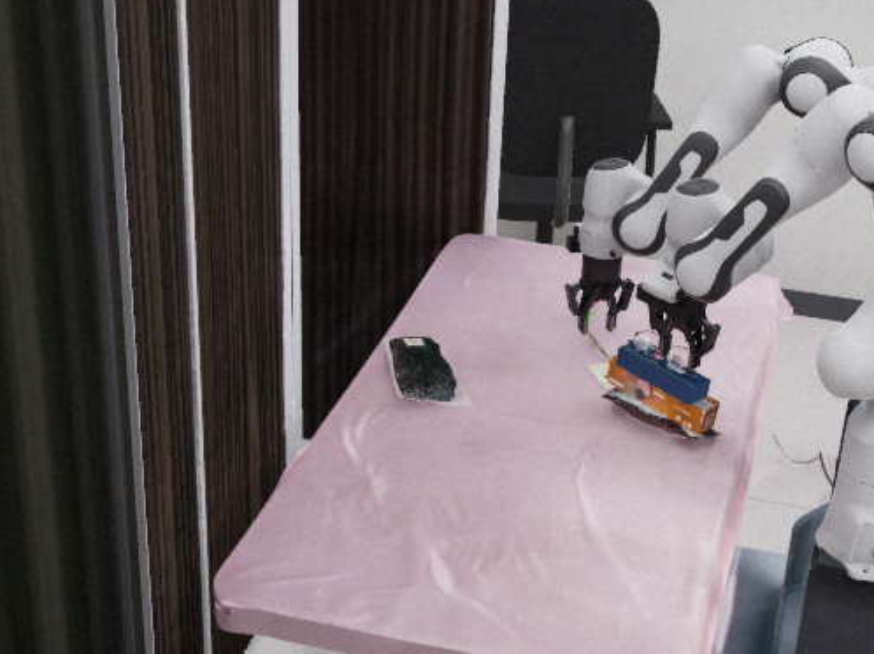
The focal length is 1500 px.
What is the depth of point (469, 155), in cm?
336.1
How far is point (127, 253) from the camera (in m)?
1.710
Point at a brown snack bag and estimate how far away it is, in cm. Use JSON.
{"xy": [636, 412], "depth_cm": 263.3}
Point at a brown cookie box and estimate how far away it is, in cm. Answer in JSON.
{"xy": [694, 416], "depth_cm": 255.8}
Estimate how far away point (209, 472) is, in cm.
259.5
